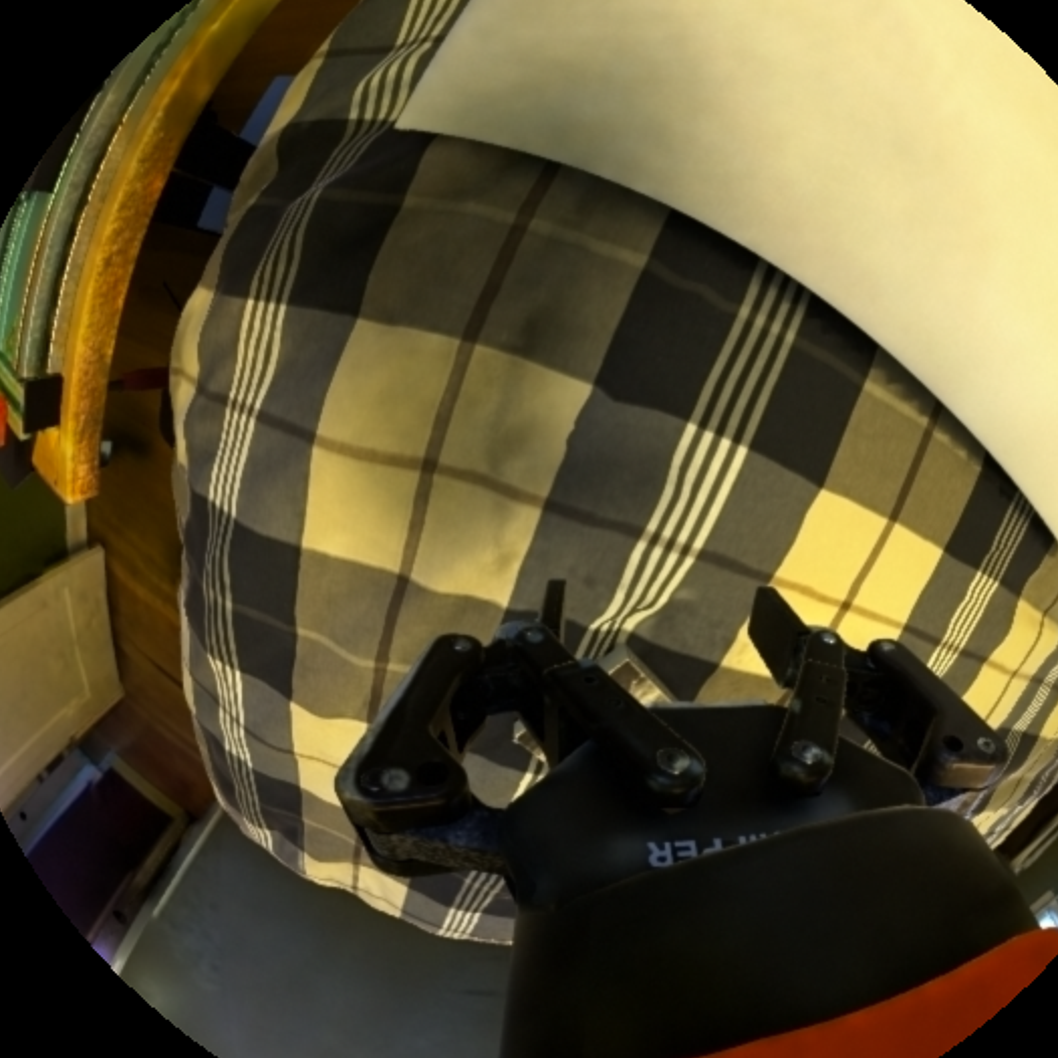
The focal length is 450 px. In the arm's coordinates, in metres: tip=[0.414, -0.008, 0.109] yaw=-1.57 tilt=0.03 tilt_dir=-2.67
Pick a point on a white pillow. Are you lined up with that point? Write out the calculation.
White pillow: pixel (760, 81)
Where the gripper would land: (631, 514)
Offset right in the image ≈ 0.039 m
Offset up in the image ≈ 0.230 m
Image right, in the arm's axes = (cos(yaw), sin(yaw)) = (cos(-1.57), sin(-1.57)) = (0.001, -1.000)
Image up, in the arm's axes = (-sin(yaw), cos(yaw)) = (1.000, 0.001)
Move = offset right × image right + offset up × image up = 0.039 × (0.001, -1.000) + 0.230 × (1.000, 0.001) = (0.230, -0.039) m
Target = tip + move = (0.414, -0.008) + (0.230, -0.039) = (0.644, -0.047) m
Distance to move = √(0.230² + (-0.039)²) = 0.233 m
Lined up (within 0.02 m)? 0.233 ≥ 0.02, so no
